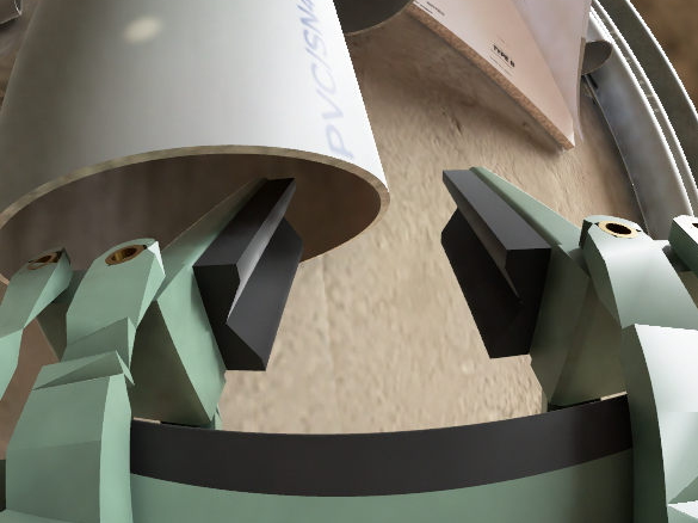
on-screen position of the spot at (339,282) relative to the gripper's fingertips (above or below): below
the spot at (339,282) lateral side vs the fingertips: left
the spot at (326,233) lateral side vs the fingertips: left
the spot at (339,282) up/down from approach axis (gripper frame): 0.056 m down
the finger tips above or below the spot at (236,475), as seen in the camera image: above
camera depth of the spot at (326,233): 0.135 m
